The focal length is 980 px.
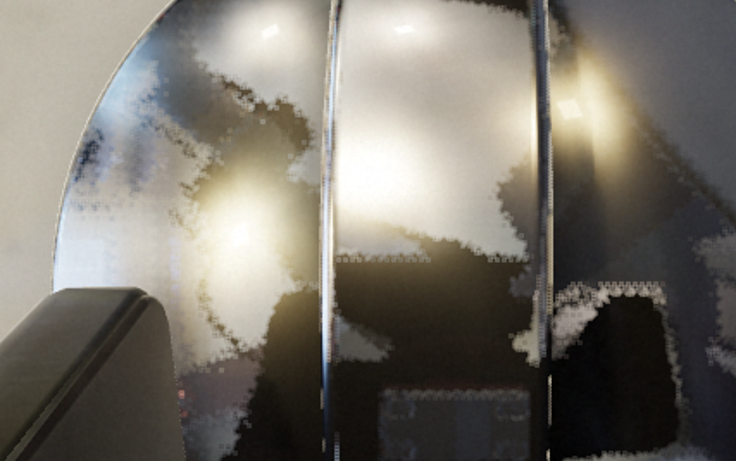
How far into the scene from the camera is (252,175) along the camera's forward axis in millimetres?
87

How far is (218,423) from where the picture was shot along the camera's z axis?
0.284 feet

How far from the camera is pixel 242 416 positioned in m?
0.086

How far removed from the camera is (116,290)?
6.5 cm

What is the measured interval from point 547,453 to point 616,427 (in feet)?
0.105

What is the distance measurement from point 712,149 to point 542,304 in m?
0.041

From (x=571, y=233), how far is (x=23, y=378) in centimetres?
4.6

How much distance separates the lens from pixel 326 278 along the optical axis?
0.052 metres

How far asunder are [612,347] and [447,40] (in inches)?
1.48

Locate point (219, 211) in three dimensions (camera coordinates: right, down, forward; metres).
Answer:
(-0.013, -0.002, 0.087)

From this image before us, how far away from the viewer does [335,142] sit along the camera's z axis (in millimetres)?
53

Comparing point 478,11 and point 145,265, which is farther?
point 145,265

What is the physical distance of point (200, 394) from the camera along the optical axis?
87mm

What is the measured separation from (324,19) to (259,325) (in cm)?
2.8

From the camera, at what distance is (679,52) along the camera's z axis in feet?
0.284

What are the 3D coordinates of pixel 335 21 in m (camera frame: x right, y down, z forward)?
(-0.002, -0.012, 0.056)

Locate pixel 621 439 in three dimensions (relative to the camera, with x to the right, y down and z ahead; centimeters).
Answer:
(2.2, 1.8, 8.1)

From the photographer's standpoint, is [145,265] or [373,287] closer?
[373,287]

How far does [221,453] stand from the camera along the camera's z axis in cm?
8.7

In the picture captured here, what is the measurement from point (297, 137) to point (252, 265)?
1.2 centimetres
